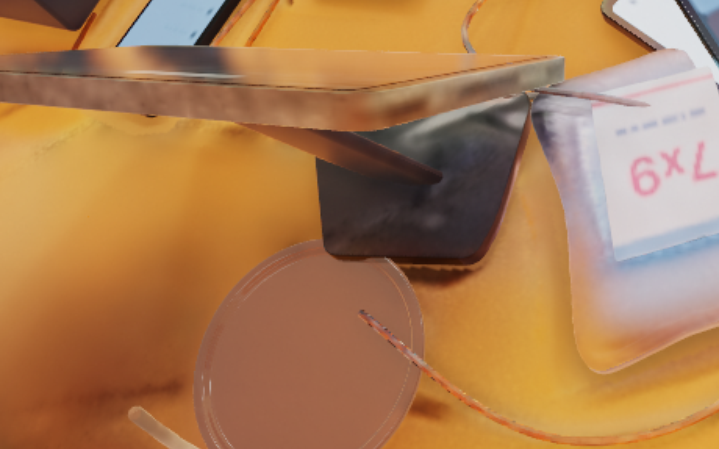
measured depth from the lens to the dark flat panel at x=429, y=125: 42.5 centimeters.
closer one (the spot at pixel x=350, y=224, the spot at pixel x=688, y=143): The spot at pixel x=688, y=143.
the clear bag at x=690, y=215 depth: 32.3 centimeters.
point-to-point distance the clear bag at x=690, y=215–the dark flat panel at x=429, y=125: 15.2 centimeters.
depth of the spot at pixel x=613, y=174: 34.7 centimeters.
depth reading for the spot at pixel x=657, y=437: 31.2 centimeters.
